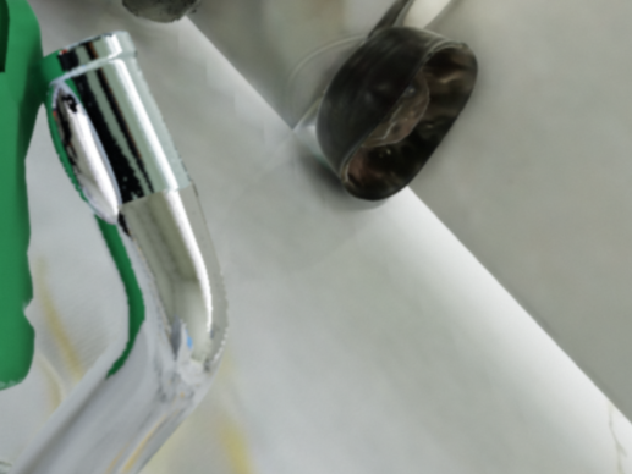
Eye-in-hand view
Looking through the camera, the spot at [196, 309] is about 20.2 cm away.
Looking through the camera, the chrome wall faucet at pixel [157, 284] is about 20.0 cm away.
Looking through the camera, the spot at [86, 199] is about 19.3 cm away.
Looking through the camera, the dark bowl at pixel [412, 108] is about 55.2 cm away.
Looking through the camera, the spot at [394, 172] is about 59.4 cm away.
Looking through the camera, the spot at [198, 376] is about 20.8 cm away.
